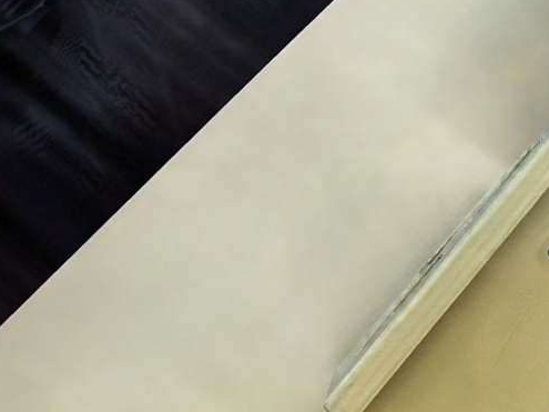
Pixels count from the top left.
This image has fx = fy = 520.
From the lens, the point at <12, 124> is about 119 cm away.
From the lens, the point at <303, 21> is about 117 cm away.
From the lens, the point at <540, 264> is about 14 cm away.
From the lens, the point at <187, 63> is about 118 cm away.
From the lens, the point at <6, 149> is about 118 cm away.
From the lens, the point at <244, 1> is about 120 cm away.
